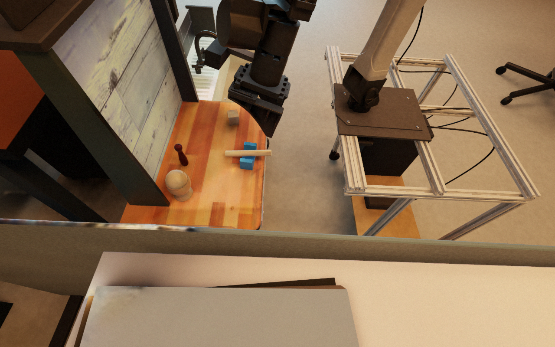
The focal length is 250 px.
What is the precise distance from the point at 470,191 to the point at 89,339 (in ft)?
2.353

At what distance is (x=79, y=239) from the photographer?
36.9 centimetres

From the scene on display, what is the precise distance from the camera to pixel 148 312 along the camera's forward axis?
0.287 meters

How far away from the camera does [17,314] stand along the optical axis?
2.877 feet

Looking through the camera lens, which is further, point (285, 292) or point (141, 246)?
point (141, 246)

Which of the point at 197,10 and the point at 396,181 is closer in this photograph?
the point at 197,10

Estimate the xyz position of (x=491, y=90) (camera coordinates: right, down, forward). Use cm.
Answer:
(147.7, -57.3, 175.0)

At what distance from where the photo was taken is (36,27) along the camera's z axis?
0.854ft

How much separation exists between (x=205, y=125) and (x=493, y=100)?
6.396 ft

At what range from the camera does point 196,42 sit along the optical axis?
0.766 metres

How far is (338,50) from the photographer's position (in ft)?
2.703

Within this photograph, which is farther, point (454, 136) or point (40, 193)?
point (454, 136)

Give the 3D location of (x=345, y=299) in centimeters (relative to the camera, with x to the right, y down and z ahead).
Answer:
(8.2, 15.3, 30.7)

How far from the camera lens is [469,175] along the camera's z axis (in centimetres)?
132.9

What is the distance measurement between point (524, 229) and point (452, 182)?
0.350m

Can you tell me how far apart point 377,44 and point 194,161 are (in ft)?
1.564

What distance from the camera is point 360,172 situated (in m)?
0.565
